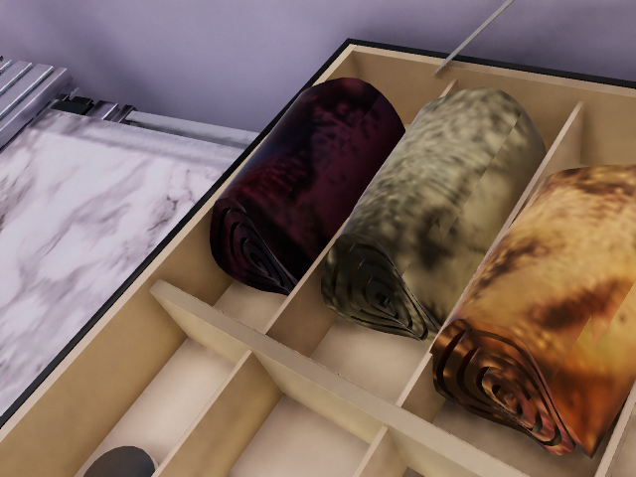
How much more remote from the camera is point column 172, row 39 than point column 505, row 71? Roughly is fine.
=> 6 in.
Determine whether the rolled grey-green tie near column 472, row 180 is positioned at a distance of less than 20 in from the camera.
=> Yes.
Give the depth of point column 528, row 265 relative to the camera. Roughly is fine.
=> 7 in.
